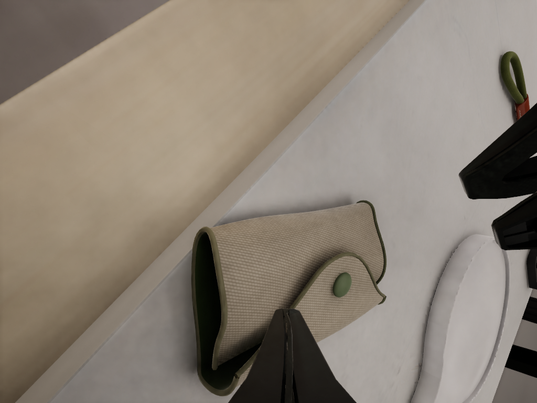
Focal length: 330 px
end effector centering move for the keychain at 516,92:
0.250 metres right, then 0.035 metres up
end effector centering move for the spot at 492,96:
0.214 metres right, then 0.033 metres up
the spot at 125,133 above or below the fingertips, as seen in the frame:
above
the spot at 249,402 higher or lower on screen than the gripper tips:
lower
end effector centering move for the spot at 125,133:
0.062 metres left, then 0.045 metres up
